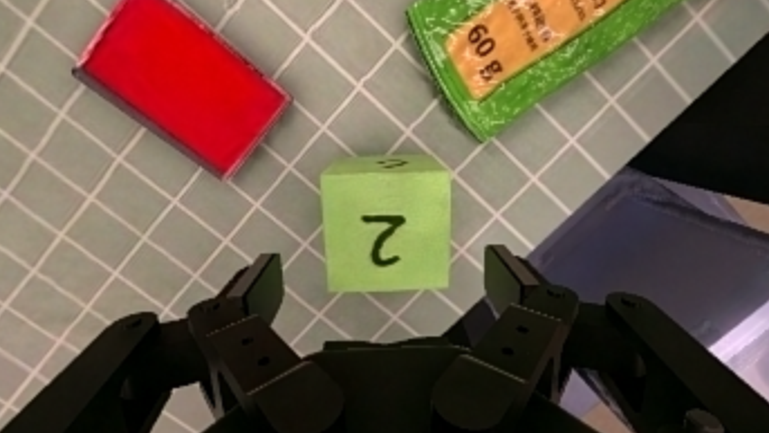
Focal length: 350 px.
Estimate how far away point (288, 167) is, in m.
0.259
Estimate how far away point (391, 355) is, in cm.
8.1
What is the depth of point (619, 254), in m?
0.399
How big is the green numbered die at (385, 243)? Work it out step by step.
True size ≈ 8.8 cm
Edge pixels: (385, 155), (385, 291)
Apparent size = 291 − 155 = 136 px
